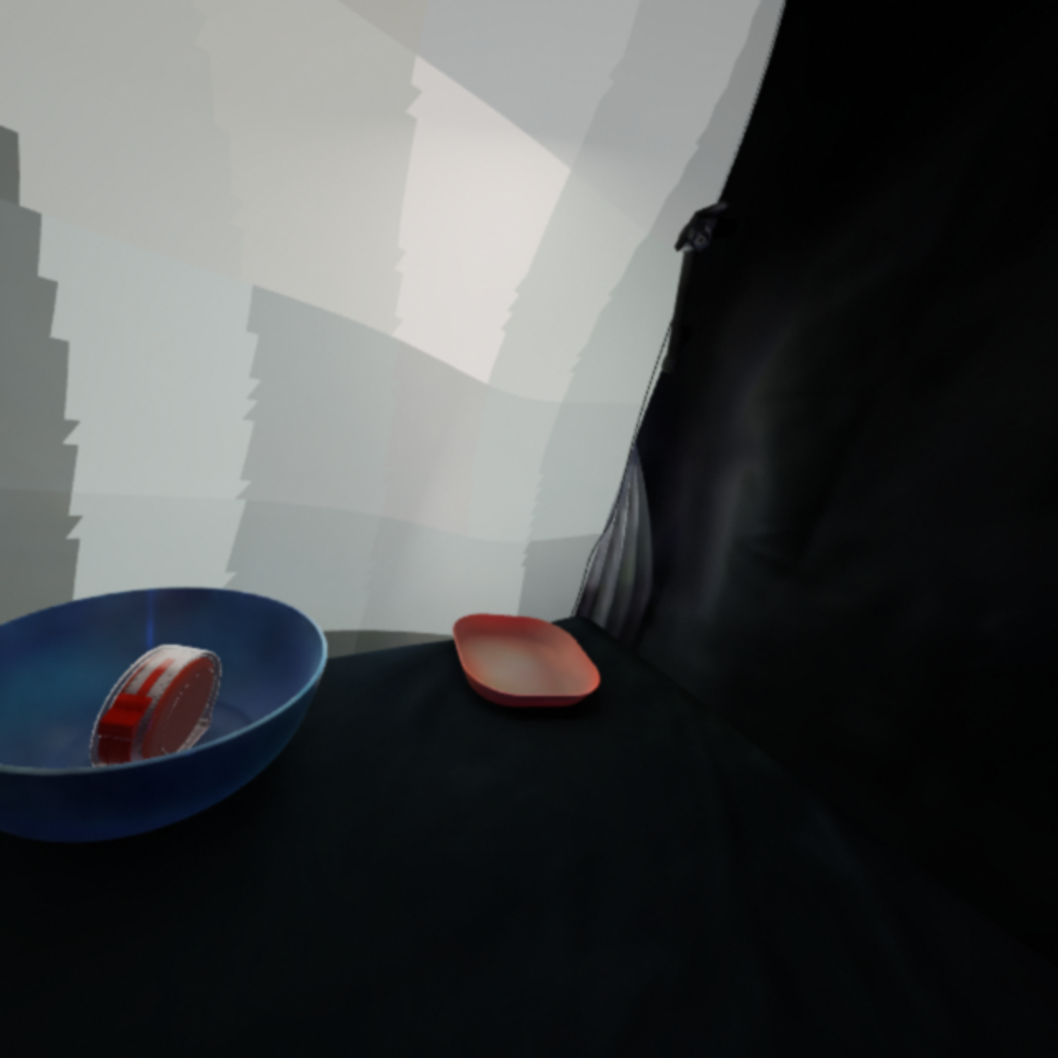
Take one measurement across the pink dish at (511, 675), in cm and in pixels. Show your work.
Real size ≈ 12.9 cm
Edges: (459, 659), (590, 659)
Size in pixels = 590 - 459 = 131 px
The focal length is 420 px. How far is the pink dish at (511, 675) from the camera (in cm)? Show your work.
Distance = focal length * real size / size in pixels = 420 * 12.9 / 131 = 41.4 cm
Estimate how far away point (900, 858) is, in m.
0.306
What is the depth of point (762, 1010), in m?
0.196
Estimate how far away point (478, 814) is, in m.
0.255
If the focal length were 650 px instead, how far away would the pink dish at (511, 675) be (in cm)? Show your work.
Distance = focal length * real size / size in pixels = 650 * 12.9 / 131 = 64.0 cm
